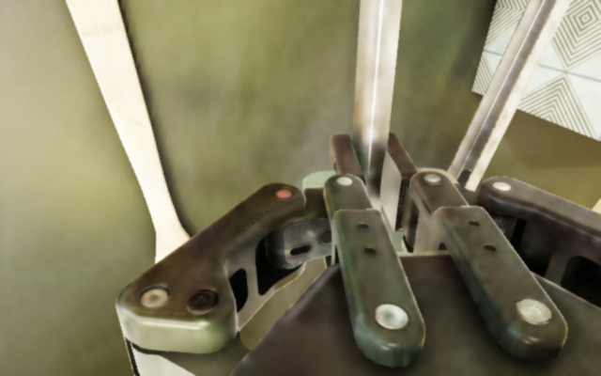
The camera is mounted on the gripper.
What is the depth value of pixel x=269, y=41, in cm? roughly 24cm
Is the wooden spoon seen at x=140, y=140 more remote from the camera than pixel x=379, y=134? yes
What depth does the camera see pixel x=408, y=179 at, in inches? roughly 5in
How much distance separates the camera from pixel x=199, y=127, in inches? roughly 10in
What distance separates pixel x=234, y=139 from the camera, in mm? roughly 257mm
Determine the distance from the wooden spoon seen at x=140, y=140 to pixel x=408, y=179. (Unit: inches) roughly 6in
